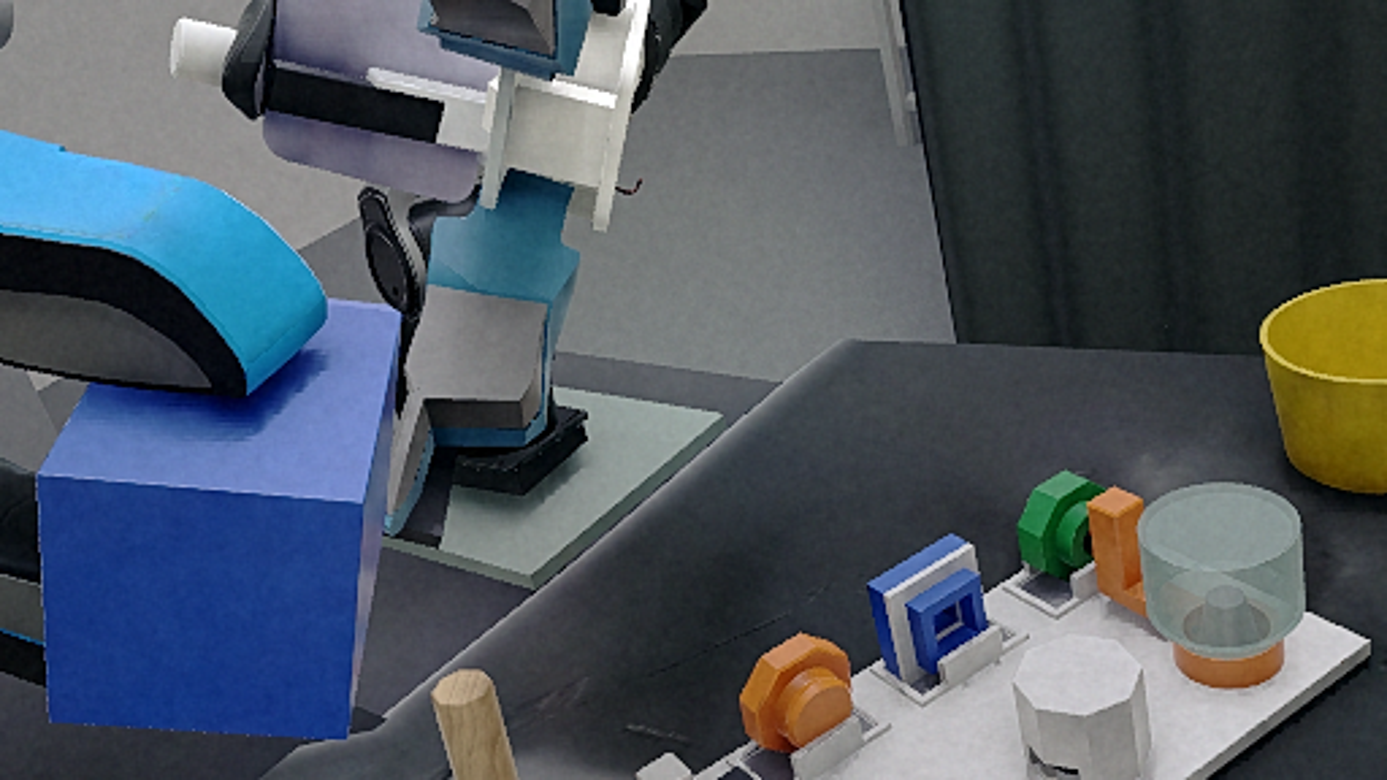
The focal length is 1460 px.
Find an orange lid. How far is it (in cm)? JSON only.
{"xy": [803, 670], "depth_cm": 54.4}
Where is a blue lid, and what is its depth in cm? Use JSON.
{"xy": [916, 610], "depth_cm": 56.0}
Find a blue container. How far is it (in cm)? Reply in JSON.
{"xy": [196, 564], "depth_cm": 20.8}
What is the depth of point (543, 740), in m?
0.616
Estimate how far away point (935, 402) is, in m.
0.796
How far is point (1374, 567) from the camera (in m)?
0.592
